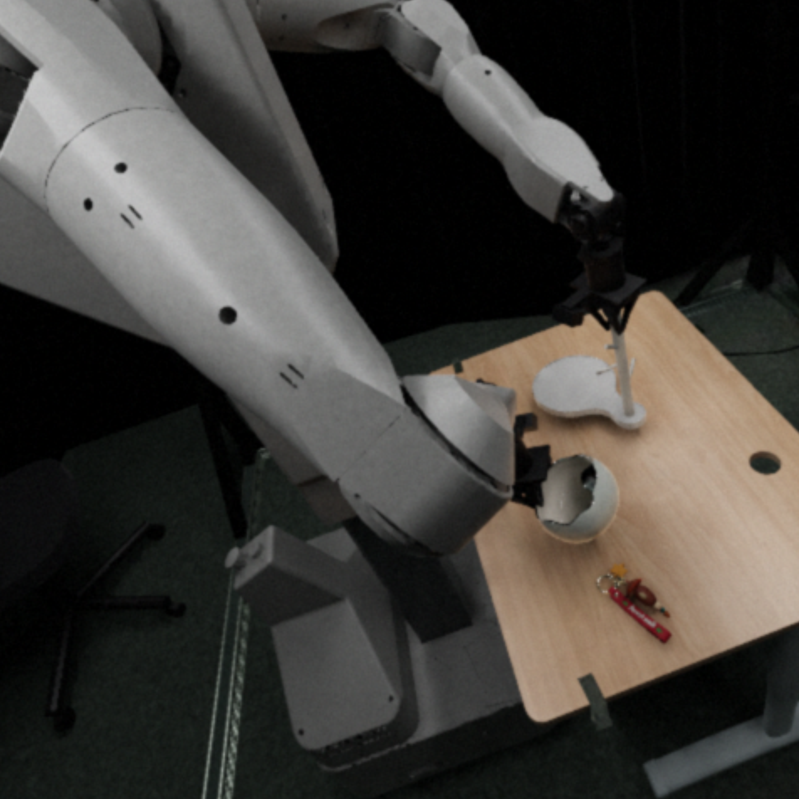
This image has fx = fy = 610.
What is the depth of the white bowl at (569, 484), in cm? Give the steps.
Actual size: about 13.3 cm
Edges: (564, 540), (592, 456)
Size in pixels = sqrt((592 - 564)^2 + (540 - 456)^2) = 89 px
Depth = focal length * actual size / size in pixels = 610 * 13.3 / 89 = 91.2 cm
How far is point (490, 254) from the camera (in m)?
2.411
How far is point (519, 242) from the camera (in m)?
2.370
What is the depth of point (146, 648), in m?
1.817
